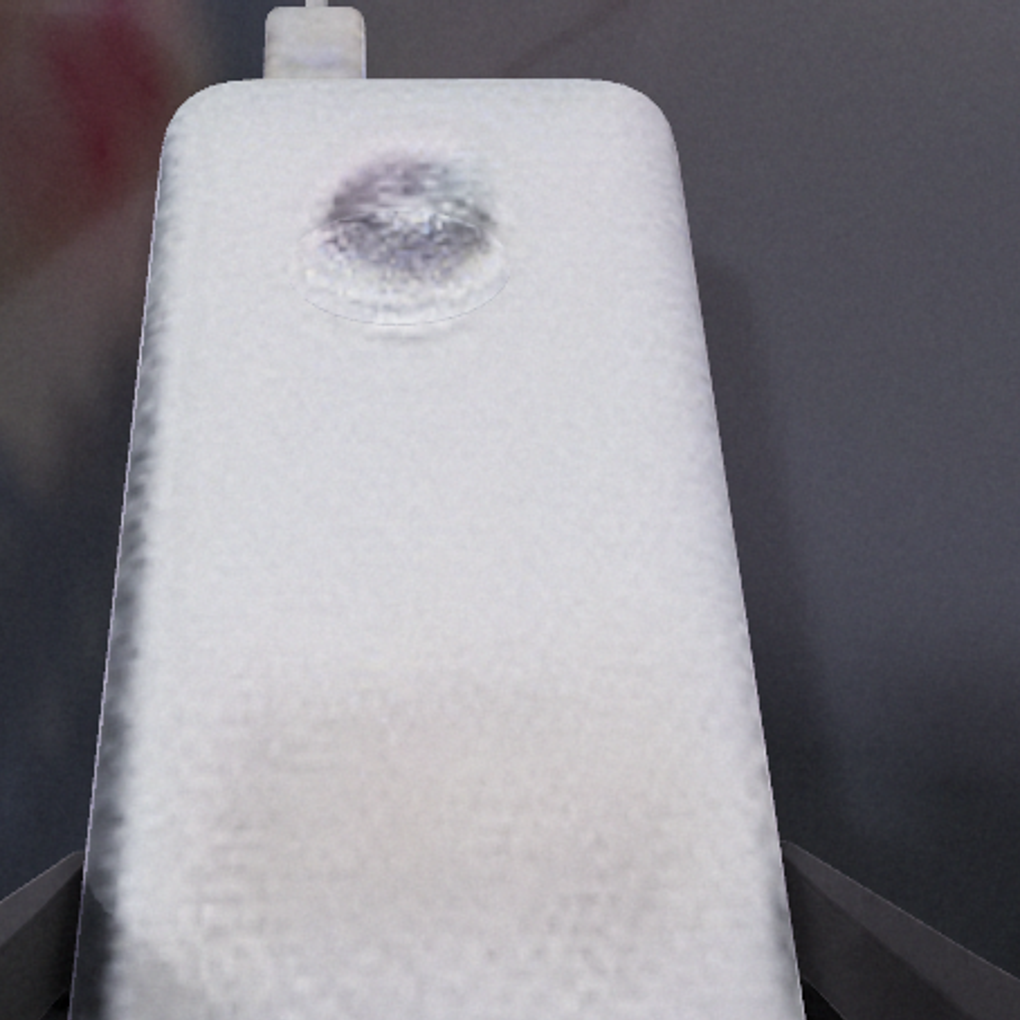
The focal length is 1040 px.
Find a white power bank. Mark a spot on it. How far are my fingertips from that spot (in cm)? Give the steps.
Where the fingertips would meet: at (434, 890), depth ~ 11.5 cm
White power bank: at (553, 857), depth ~ 10.2 cm
Ahead = object depth - fingertip depth = 10.2 - 11.5 = -1.3 cm
Right of the fingertips ~ 1.2 cm
Down from the fingertips ~ -0.6 cm
Straight-line distance = sqrt(ahead**2 + right**2 + down**2) = sqrt((-1.3)**2 + 1.2**2 + (-0.6)**2) = 1.9 cm
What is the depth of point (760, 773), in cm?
10.6
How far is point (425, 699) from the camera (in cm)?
10.8
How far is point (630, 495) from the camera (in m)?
0.117
